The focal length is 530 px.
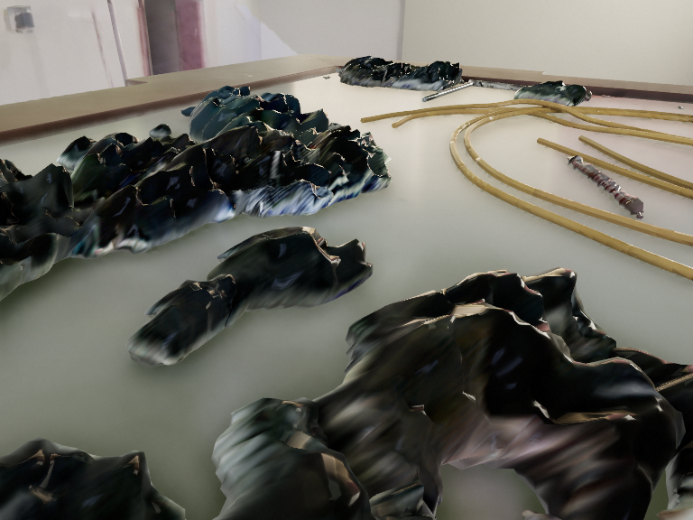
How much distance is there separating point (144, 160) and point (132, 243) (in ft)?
0.150

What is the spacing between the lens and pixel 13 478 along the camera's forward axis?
6.0 centimetres

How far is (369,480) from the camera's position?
0.072 metres

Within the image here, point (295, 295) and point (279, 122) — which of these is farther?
point (279, 122)

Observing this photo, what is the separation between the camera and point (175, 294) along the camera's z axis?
10.7 centimetres

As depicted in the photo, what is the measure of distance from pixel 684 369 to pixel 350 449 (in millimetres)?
60

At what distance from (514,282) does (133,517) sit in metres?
0.072

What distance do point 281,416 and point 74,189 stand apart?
131mm

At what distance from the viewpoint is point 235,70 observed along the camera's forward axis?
0.475m

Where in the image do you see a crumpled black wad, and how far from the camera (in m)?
[136,214], 0.144 m

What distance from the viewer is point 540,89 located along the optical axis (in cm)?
38.4

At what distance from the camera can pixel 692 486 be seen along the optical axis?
0.073m

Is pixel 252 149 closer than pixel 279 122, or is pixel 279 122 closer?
pixel 252 149

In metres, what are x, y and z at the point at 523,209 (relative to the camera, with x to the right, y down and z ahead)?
(0.063, -0.018, 0.187)

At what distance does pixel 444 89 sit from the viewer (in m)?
0.435

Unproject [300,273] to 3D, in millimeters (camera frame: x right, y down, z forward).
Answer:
(-10, 3, 117)

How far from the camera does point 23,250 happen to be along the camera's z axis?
4.98 inches
